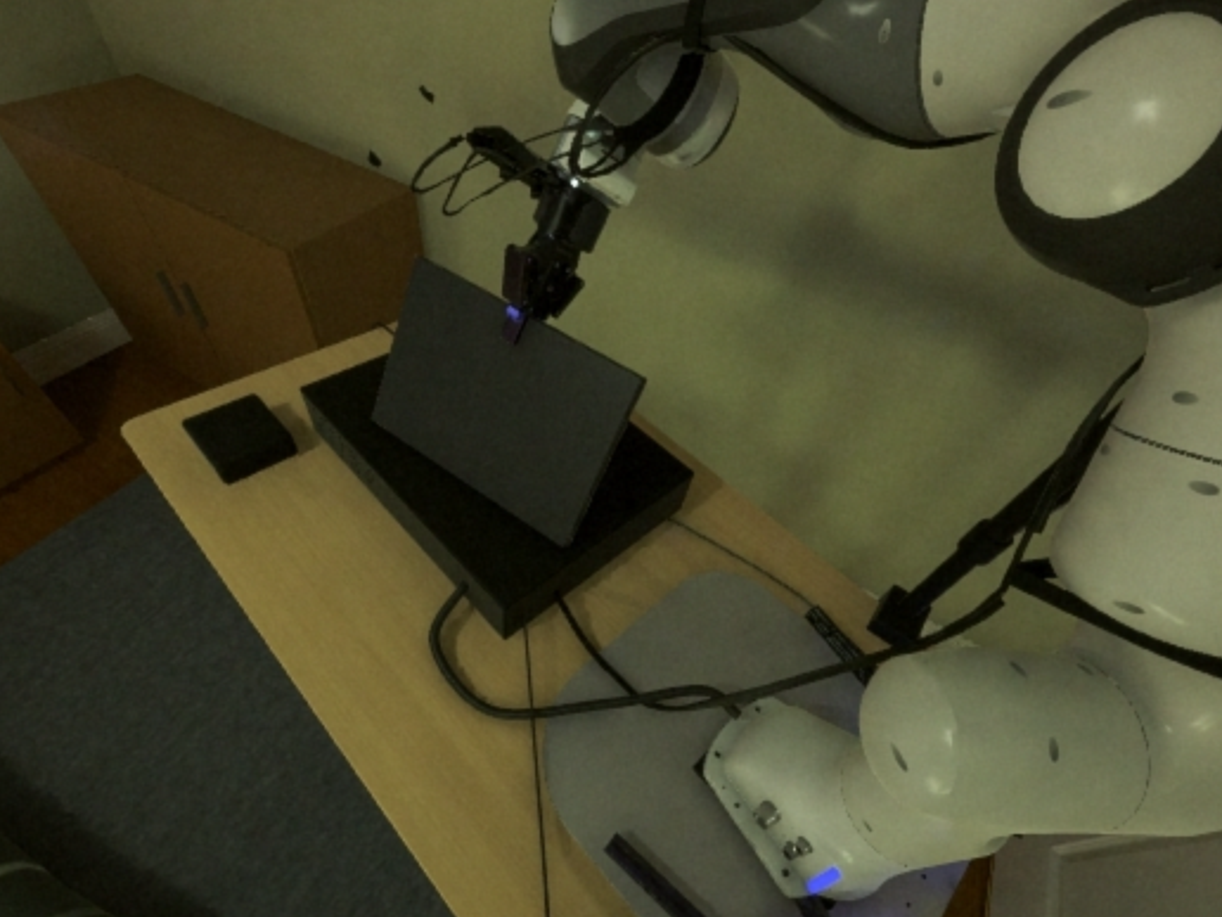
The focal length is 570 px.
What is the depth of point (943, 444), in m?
1.36
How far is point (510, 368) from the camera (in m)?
0.68
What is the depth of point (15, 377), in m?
1.65
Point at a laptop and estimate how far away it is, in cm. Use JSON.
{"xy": [574, 394], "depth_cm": 65.7}
